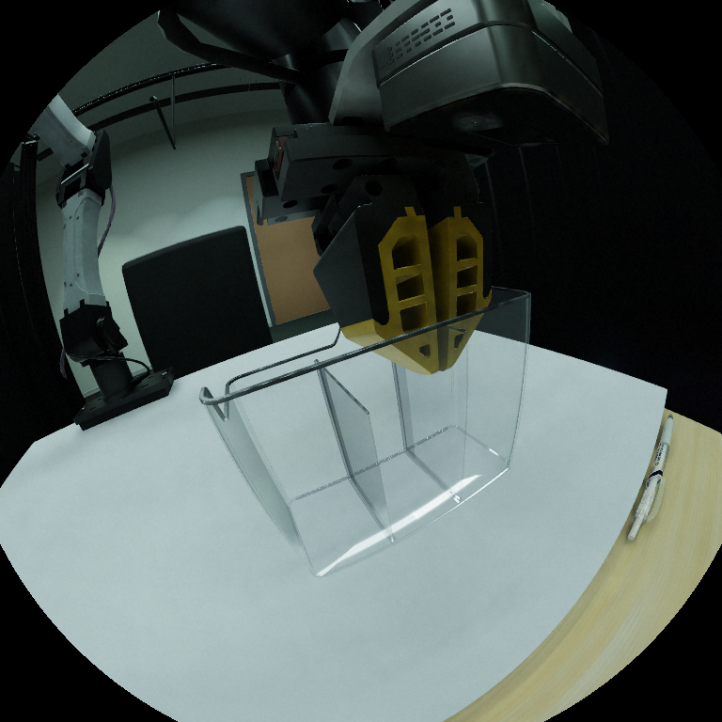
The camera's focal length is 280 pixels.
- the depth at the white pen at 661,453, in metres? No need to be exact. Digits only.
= 0.11
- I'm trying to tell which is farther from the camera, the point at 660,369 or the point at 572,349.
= point at 572,349
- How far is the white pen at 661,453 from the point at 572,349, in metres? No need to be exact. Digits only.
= 1.14
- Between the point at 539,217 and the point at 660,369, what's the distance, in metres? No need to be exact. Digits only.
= 0.79
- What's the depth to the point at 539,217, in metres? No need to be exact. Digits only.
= 0.91
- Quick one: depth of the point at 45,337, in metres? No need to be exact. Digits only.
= 0.72
